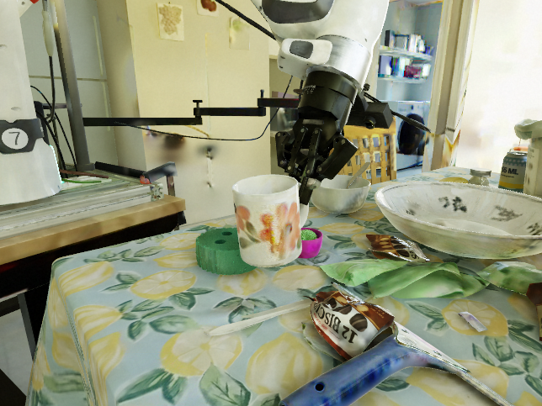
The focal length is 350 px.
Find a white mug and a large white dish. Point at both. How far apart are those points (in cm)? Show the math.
White mug: at (255, 200), depth: about 40.0 cm
Large white dish: at (516, 224), depth: about 66.8 cm
Difference across the image: about 46.5 cm
Depth difference = 66.8 - 40.0 = 26.8 cm
Straight-line distance = sqrt(difference across the image^2 + depth difference^2) = sqrt(46.5^2 + 26.8^2) = 53.7 cm
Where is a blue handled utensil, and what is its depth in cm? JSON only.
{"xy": [401, 355], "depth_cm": 30.2}
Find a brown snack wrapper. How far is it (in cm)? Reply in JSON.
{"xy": [353, 324], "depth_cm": 34.5}
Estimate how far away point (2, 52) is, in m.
0.549
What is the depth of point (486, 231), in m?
0.656
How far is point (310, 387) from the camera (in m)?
0.267
